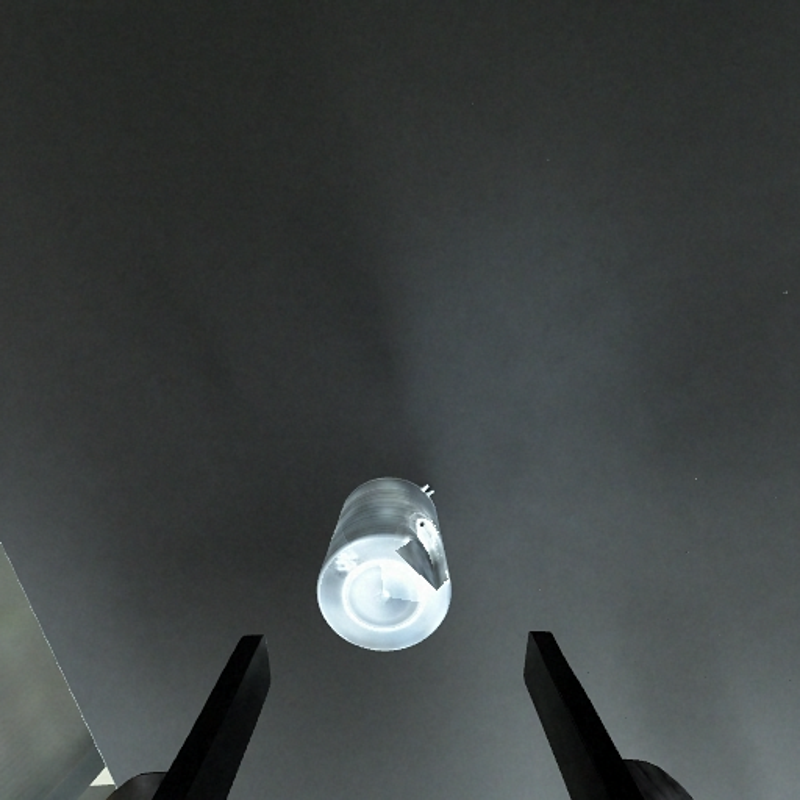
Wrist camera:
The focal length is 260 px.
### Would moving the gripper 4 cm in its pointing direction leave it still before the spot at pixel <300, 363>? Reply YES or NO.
YES.

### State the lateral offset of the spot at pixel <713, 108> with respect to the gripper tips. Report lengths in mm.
right: 150

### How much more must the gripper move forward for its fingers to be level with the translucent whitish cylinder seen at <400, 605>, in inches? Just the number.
0.4

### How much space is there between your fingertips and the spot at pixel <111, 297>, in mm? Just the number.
210

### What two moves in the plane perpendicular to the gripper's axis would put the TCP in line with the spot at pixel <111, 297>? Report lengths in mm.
left: 154, then up: 129

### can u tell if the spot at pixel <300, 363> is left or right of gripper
left

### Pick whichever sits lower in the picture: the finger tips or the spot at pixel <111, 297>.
The finger tips.

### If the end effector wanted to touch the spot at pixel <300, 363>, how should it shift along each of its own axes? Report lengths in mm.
left: 55, then up: 94, then forward: 61

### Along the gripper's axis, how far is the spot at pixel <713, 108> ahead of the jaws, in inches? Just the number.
2.4

